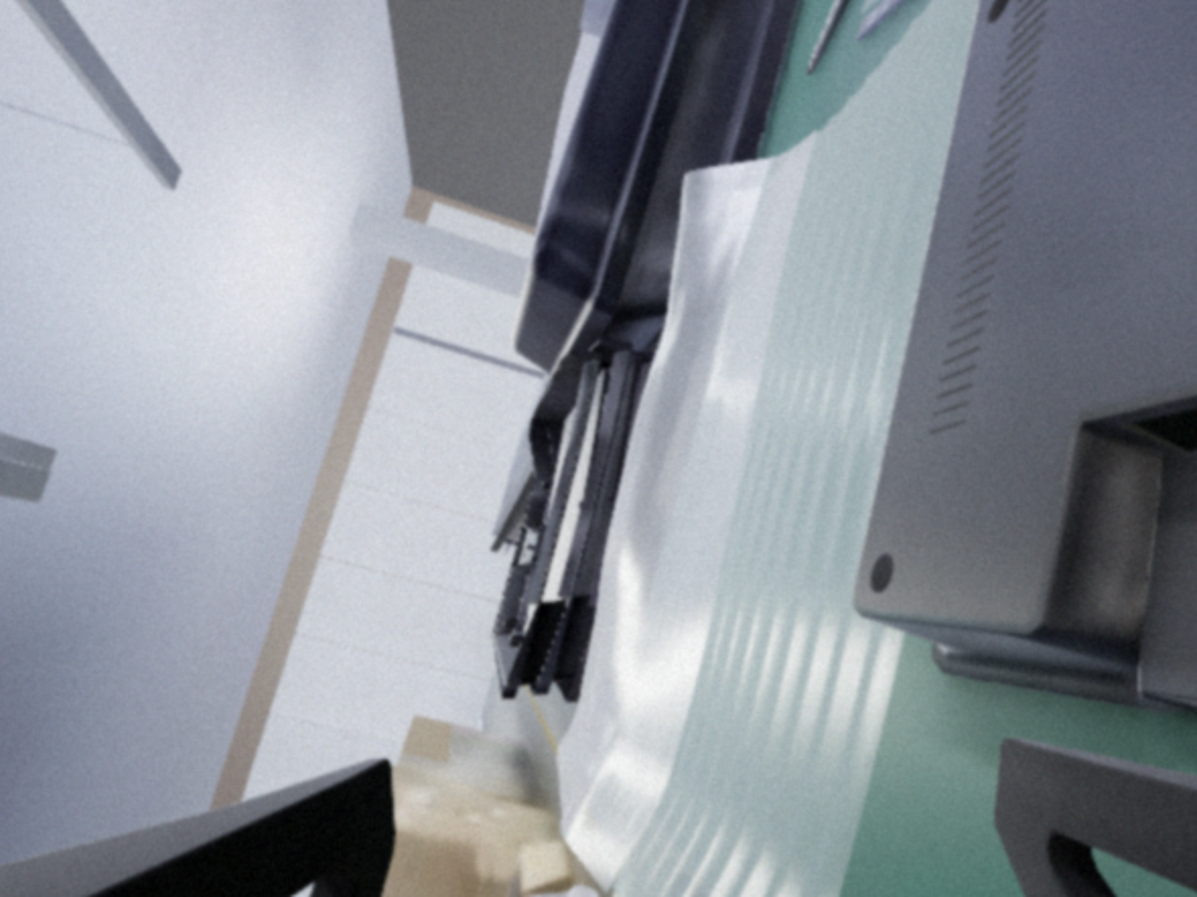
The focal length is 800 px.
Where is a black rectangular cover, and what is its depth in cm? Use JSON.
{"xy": [579, 234], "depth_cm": 66.4}
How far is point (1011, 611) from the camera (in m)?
0.17
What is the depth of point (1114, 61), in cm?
18.8
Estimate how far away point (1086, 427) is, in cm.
16.4
